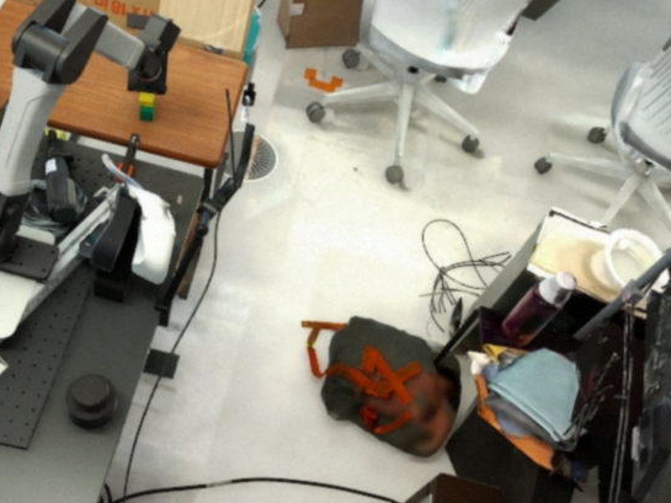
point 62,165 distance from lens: 1.39 m
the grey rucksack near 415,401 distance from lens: 2.09 m
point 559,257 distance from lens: 1.94 m
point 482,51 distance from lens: 2.37 m
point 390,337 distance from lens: 2.20 m
